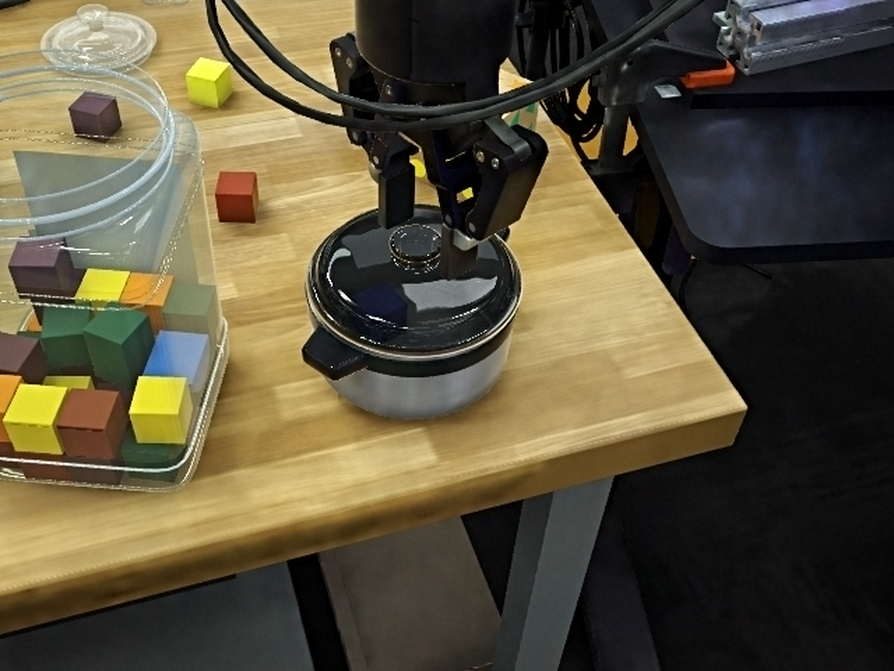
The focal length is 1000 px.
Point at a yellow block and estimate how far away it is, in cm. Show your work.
Pixel: (211, 85)
Opposite edges: (185, 78), (231, 87)
Apparent size = √((231 - 185)² + (87 - 78)²) = 47 px
Physical size ≈ 3.7 cm
Distance from the camera = focal length · physical size / apparent size = 1000 · 3.7 / 47 = 78.7 cm
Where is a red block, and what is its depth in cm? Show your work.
Pixel: (238, 200)
Opposite edges: (235, 222), (237, 172)
Apparent size = √((237 - 235)² + (222 - 172)²) = 50 px
Physical size ≈ 3.4 cm
Distance from the camera = focal length · physical size / apparent size = 1000 · 3.4 / 50 = 68.0 cm
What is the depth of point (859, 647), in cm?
130.4
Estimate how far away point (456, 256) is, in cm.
53.5
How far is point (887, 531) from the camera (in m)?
1.431
